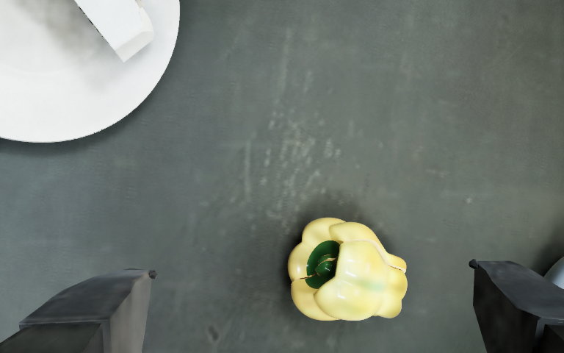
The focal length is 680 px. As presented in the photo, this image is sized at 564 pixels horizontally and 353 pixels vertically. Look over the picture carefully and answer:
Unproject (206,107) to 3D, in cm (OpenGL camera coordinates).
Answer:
(-3.7, 3.4, -33.2)

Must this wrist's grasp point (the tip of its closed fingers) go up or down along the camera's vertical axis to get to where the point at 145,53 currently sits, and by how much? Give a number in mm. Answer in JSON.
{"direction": "up", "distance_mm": 73}

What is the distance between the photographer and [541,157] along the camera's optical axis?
0.421m

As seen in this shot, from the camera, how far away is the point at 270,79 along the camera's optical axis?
344 mm

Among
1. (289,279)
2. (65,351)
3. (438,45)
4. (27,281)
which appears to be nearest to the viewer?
(65,351)

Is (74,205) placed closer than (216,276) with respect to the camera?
Yes

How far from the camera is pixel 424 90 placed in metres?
0.382

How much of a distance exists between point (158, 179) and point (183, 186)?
0.013 metres

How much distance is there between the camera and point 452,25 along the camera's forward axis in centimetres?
38.7

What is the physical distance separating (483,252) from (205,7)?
219 millimetres

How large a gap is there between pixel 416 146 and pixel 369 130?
33 millimetres

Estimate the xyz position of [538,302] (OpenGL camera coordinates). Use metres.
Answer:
(0.042, -0.021, -0.112)

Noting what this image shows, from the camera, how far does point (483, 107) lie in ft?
1.313

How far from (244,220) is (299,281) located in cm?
4.1

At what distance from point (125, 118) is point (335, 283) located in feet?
0.410

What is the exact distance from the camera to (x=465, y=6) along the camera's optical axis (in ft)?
1.277

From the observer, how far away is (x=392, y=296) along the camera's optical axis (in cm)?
34.5

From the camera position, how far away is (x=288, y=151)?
35.1cm

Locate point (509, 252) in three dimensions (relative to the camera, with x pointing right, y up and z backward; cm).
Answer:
(14.0, -4.7, -41.7)

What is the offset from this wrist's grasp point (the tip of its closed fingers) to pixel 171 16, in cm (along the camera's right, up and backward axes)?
(-5.6, 9.0, -17.4)

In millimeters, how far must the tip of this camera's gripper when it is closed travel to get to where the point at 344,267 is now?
186

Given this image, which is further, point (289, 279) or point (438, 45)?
point (438, 45)

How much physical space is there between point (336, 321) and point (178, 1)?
0.615 ft

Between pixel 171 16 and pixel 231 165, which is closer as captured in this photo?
pixel 171 16

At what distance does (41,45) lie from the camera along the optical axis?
0.973ft

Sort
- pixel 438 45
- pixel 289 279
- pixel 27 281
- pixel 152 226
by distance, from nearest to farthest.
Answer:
pixel 27 281 → pixel 152 226 → pixel 289 279 → pixel 438 45

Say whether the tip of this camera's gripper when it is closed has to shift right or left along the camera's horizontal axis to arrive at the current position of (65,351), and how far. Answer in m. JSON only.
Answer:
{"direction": "left", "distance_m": 0.036}
